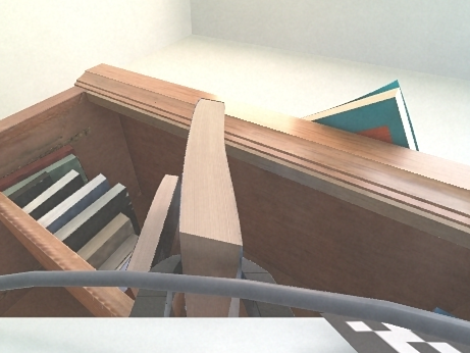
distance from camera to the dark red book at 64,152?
About 515 mm.

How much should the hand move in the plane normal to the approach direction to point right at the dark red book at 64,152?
The in-plane displacement from the gripper axis to the dark red book at 64,152 amounts to 262 mm to the left and 87 mm up.

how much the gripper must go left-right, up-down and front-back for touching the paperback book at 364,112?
To get to the paperback book at 364,112: 204 mm to the right, 133 mm up and 150 mm forward.

